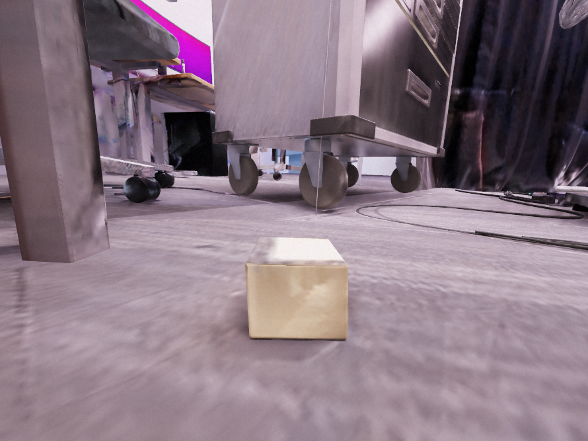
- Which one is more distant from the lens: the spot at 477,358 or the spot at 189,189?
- the spot at 189,189
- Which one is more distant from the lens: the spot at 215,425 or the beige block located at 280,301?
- the beige block located at 280,301
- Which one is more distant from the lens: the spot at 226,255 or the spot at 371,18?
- the spot at 371,18
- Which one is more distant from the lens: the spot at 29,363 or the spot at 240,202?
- the spot at 240,202
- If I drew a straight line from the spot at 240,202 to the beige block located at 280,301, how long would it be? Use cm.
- 53.9 centimetres
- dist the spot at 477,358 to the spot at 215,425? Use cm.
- 13.0 centimetres
